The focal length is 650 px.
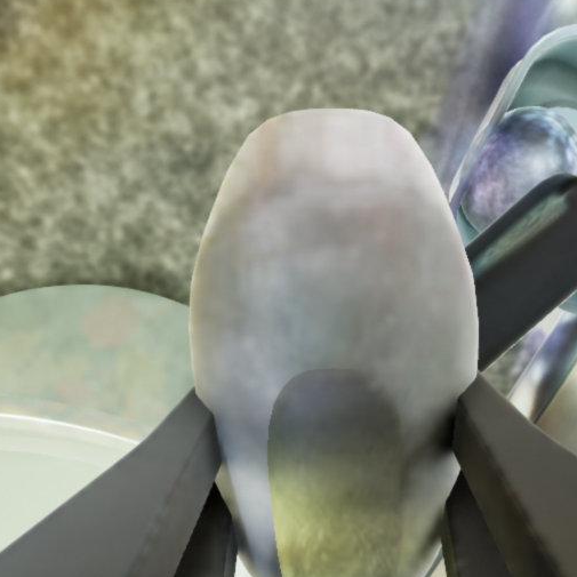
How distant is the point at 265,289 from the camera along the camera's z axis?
2.94 inches

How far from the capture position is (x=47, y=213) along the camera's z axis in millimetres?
306

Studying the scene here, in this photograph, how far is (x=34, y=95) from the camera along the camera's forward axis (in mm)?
288

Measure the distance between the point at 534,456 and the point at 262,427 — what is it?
3.2cm

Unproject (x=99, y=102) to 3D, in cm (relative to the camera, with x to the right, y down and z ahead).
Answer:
(-8.4, -8.3, 29.0)

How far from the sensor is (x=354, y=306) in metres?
0.073

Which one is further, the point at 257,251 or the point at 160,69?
the point at 160,69

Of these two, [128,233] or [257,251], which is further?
[128,233]

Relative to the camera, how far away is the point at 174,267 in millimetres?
318

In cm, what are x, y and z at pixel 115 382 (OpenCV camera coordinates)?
(-5.7, 3.1, 22.0)

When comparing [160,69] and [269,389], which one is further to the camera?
[160,69]

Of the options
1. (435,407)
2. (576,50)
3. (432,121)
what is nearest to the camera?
(435,407)

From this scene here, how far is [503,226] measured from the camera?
0.195 meters

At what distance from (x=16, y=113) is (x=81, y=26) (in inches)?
1.91

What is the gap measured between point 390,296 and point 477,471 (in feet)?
0.079

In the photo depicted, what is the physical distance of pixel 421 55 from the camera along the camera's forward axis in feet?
0.951

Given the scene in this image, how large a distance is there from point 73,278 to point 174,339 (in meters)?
0.081

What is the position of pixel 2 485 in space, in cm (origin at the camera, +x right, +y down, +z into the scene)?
(-14.4, 9.9, 34.6)

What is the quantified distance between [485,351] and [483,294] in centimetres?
1.8

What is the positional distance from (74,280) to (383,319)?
269 mm

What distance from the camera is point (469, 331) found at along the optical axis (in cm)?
8.4

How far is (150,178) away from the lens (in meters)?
0.303

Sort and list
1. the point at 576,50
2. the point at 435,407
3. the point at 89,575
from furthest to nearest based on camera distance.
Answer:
the point at 576,50
the point at 435,407
the point at 89,575
